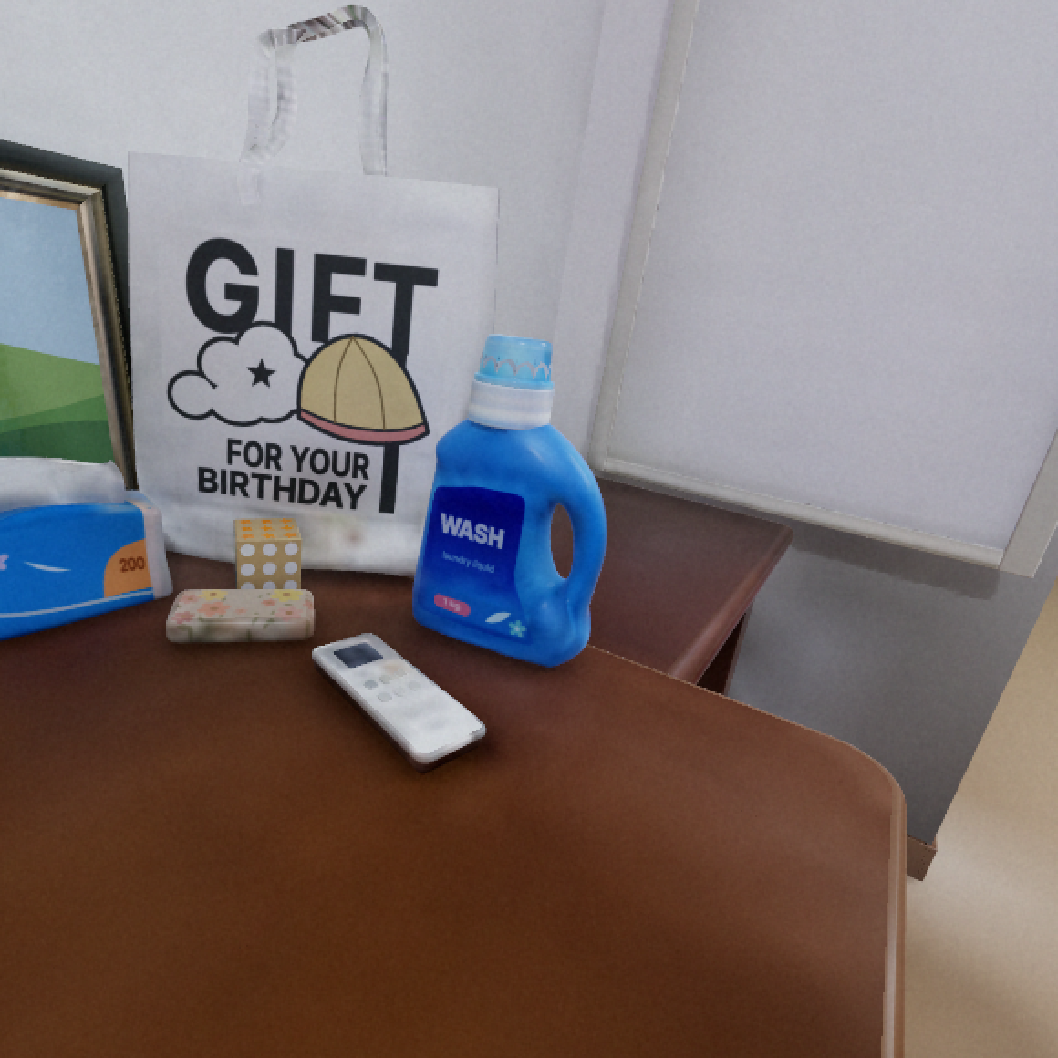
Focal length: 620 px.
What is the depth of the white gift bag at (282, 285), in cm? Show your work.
True size ≈ 31.2 cm
Endpoints: (129, 279), (495, 295)
Size in pixels = √((495 − 129)² + (295 − 279)²) = 366 px
Depth = focal length × true size / size in pixels = 620 × 31.2 / 366 = 52.9 cm
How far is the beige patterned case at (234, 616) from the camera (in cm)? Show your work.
True size ≈ 10.6 cm
Endpoints: (167, 616), (313, 616)
Size in pixels = 313 − 167 = 146 px
Depth = focal length × true size / size in pixels = 620 × 10.6 / 146 = 45.0 cm
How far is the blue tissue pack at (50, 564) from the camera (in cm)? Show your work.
True size ≈ 12.9 cm
Endpoints: (50, 457), (50, 628)
Size in pixels = 628 − 457 = 171 px
Depth = focal length × true size / size in pixels = 620 × 12.9 / 171 = 46.8 cm
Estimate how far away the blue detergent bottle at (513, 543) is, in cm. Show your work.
True size ≈ 20.1 cm
Endpoints: (495, 650), (539, 390)
Size in pixels = √((539 − 495)² + (650 − 390)²) = 264 px
Depth = focal length × true size / size in pixels = 620 × 20.1 / 264 = 47.2 cm
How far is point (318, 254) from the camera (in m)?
0.523
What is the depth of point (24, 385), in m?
0.580
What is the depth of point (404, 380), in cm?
54.7
